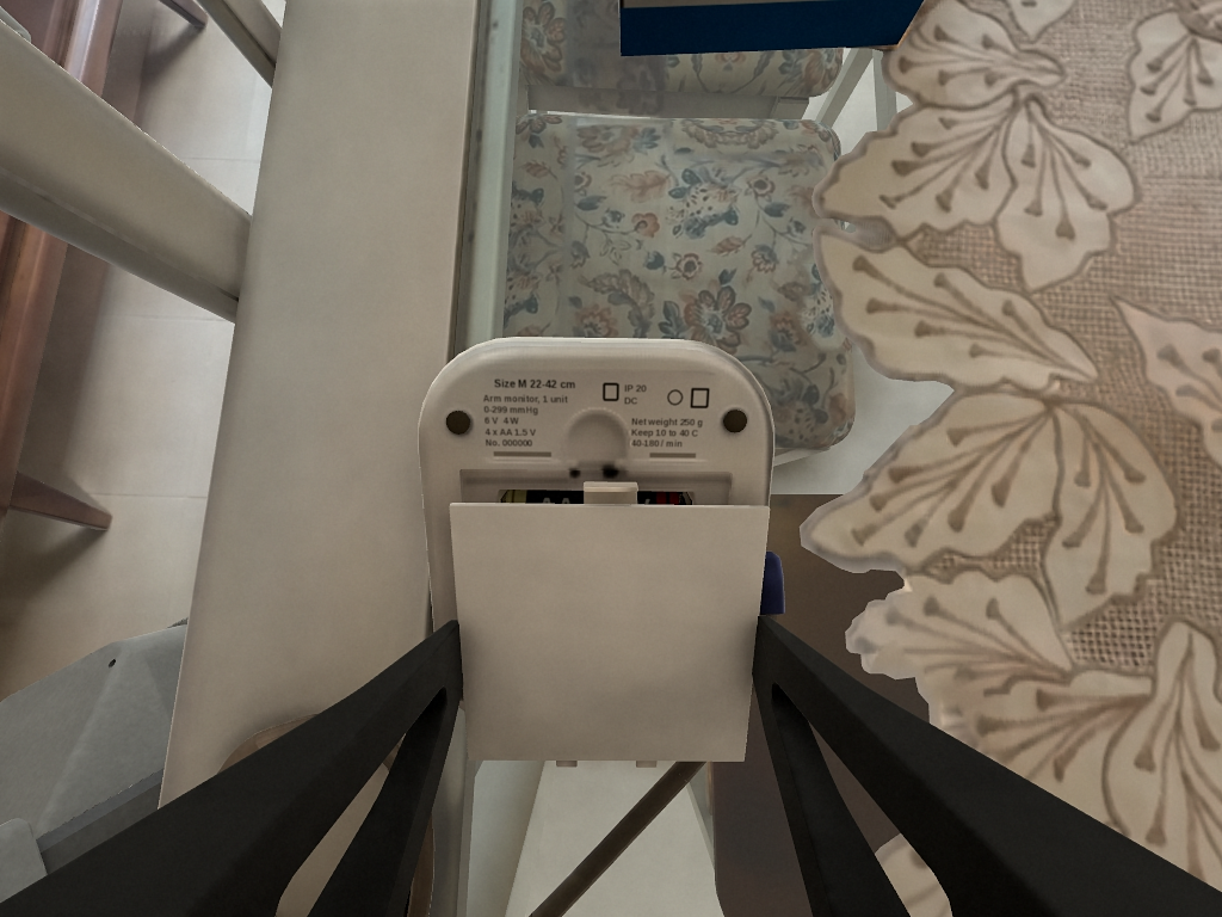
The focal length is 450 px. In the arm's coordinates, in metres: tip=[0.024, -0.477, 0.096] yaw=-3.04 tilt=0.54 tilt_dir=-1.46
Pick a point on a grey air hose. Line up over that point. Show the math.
Grey air hose: at (616, 847)
Going straight down, the gripper lands at: (607, 618)
Error right in the picture ~ 0.005 m
Error up in the picture ~ -0.084 m
Picture right, in the arm's axes = (cos(yaw), sin(yaw)) = (cos(-3.04), sin(-3.04)) = (-0.995, -0.101)
Picture up, in the arm's axes = (-sin(yaw), cos(yaw)) = (0.101, -0.995)
Move = error right * picture right + error up * picture up = 0.005 * (-0.995, -0.101) + (-0.084) * (0.101, -0.995) = (-0.013, 0.083) m
Goal = tip + move = (0.024, -0.477) + (-0.013, 0.083) = (0.011, -0.394) m
Length of the move = sqrt((-0.013)**2 + 0.083**2) = 0.084 m
Lined up before moving (within 0.02 m)? 0.084 >= 0.02, so no
